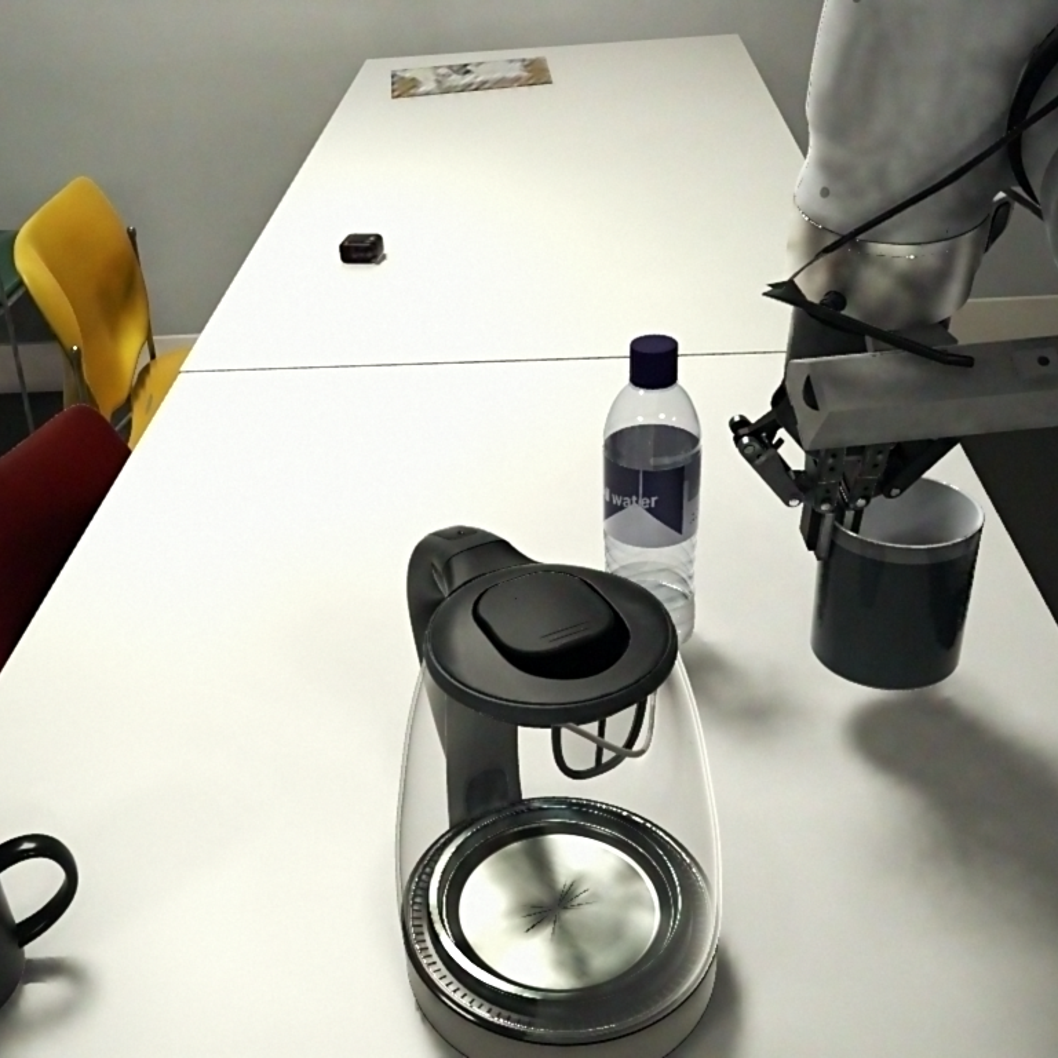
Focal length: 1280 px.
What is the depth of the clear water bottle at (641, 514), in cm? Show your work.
Real size ≈ 6.1 cm
Edges: (603, 514), (699, 514)
Size in the image = 699 − 603 = 96 px
Depth = focal length × real size ÷ size in the image = 1280 × 6.1 ÷ 96 = 81.3 cm
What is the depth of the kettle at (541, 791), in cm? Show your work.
Real size ≈ 14.2 cm
Edges: (399, 791), (713, 791)
Size in the image = 713 − 399 = 314 px
Depth = focal length × real size ÷ size in the image = 1280 × 14.2 ÷ 314 = 57.9 cm
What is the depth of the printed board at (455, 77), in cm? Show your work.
Real size ≈ 29.8 cm
Edges: (391, 84), (549, 69)
Size in the image = √((549 − 391)² + (84 − 69)²) = 159 px
Depth = focal length × real size ÷ size in the image = 1280 × 29.8 ÷ 159 = 239.9 cm
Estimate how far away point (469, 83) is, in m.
2.359
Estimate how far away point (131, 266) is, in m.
2.041
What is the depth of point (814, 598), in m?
0.775
